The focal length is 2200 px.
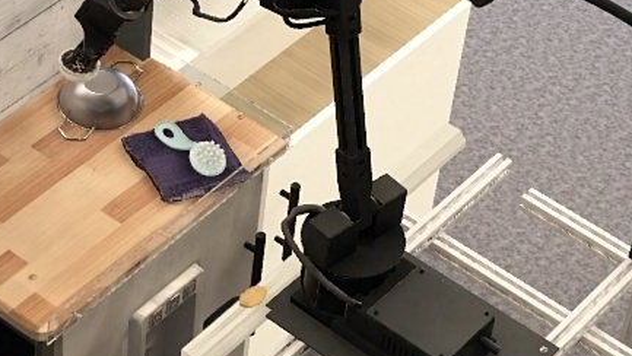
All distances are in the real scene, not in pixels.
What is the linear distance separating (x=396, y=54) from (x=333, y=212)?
24.25 inches

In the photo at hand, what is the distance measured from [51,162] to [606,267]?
3.557ft

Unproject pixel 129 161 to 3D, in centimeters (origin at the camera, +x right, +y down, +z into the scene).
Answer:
(-20.4, -1.8, 239.4)

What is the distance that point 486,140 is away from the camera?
335.9 cm

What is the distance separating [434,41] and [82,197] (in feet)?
2.06

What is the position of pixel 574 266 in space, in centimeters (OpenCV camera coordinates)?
(37.2, 12.7, 318.7)

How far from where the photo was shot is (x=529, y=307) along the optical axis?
2.33 metres

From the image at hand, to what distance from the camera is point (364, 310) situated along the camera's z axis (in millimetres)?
2184

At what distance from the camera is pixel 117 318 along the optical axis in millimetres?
2366

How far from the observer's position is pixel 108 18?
2.31 metres

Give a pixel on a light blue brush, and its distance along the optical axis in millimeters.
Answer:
(205, 161), 2359 millimeters

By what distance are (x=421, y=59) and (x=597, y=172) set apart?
0.63 metres

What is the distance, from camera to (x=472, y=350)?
2.19 metres

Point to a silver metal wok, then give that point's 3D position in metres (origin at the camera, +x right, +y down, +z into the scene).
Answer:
(82, 105), at (-0.257, -0.080, 2.418)

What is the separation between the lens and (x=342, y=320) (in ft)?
7.28

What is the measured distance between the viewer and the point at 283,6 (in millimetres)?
2018
